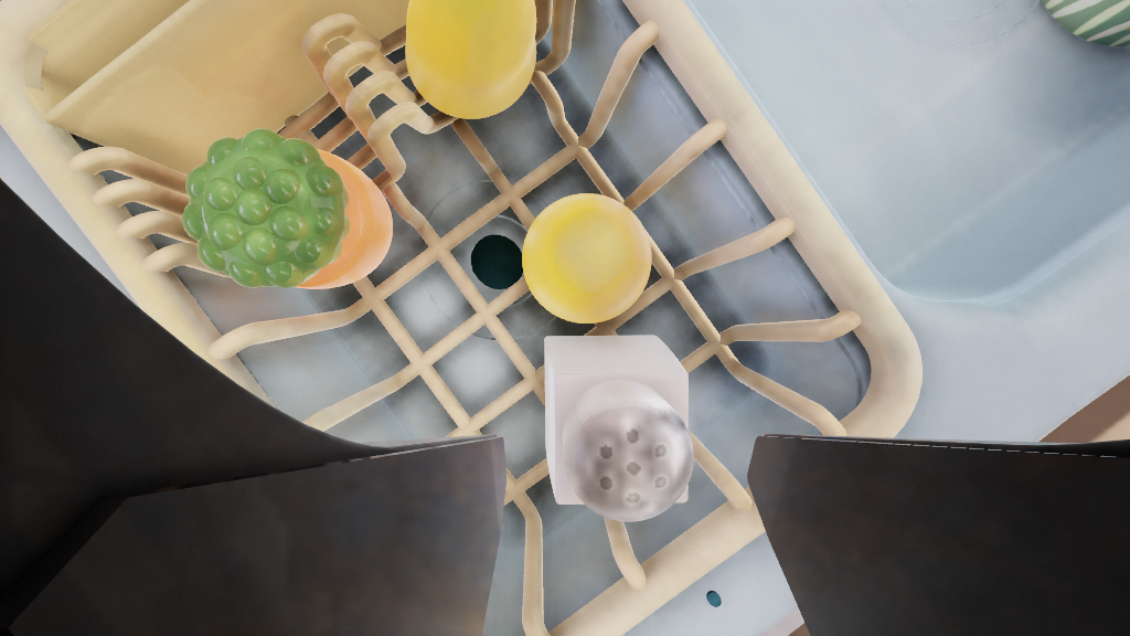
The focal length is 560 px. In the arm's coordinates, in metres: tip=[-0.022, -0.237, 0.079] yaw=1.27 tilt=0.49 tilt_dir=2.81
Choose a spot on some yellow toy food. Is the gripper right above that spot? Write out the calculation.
Yellow toy food: pixel (576, 262)
Where the gripper would land: (622, 442)
Offset right in the picture ~ -0.009 m
Offset up in the picture ~ 0.039 m
Picture right, in the arm's axes = (cos(yaw), sin(yaw)) = (cos(1.27), sin(1.27)) = (0.296, 0.955)
Picture up, in the arm's axes = (-sin(yaw), cos(yaw)) = (-0.955, 0.296)
Move = offset right * picture right + offset up * picture up = -0.009 * (0.296, 0.955) + 0.039 * (-0.955, 0.296) = (-0.040, 0.003) m
Goal = tip + move = (-0.022, -0.237) + (-0.040, 0.003) = (-0.062, -0.234) m
Length of the move = sqrt((-0.040)**2 + 0.003**2) = 0.040 m
Lined up (within 0.02 m)? 0.040 >= 0.02, so no
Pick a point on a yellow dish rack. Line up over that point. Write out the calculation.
Yellow dish rack: pixel (233, 73)
Where the gripper would land: (622, 442)
Offset right in the picture ~ -0.090 m
Offset up in the picture ~ 0.084 m
Picture right, in the arm's axes = (cos(yaw), sin(yaw)) = (cos(1.27), sin(1.27)) = (0.296, 0.955)
Picture up, in the arm's axes = (-sin(yaw), cos(yaw)) = (-0.955, 0.296)
Move = offset right * picture right + offset up * picture up = -0.090 * (0.296, 0.955) + 0.084 * (-0.955, 0.296) = (-0.107, -0.061) m
Goal = tip + move = (-0.022, -0.237) + (-0.107, -0.061) = (-0.129, -0.298) m
Length of the move = sqrt((-0.107)**2 + (-0.061)**2) = 0.123 m
Lined up before the move (within 0.02 m)? 0.123 >= 0.02, so no
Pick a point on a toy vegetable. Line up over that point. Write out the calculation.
Toy vegetable: pixel (237, 209)
Where the gripper would land: (622, 442)
Offset right in the picture ~ -0.076 m
Offset up in the picture ~ 0.049 m
Picture right, in the arm's axes = (cos(yaw), sin(yaw)) = (cos(1.27), sin(1.27)) = (0.296, 0.955)
Picture up, in the arm's axes = (-sin(yaw), cos(yaw)) = (-0.955, 0.296)
Move = offset right * picture right + offset up * picture up = -0.076 * (0.296, 0.955) + 0.049 * (-0.955, 0.296) = (-0.069, -0.058) m
Goal = tip + move = (-0.022, -0.237) + (-0.069, -0.058) = (-0.091, -0.295) m
Length of the move = sqrt((-0.069)**2 + (-0.058)**2) = 0.090 m
Lined up before the move (within 0.02 m)? 0.090 >= 0.02, so no
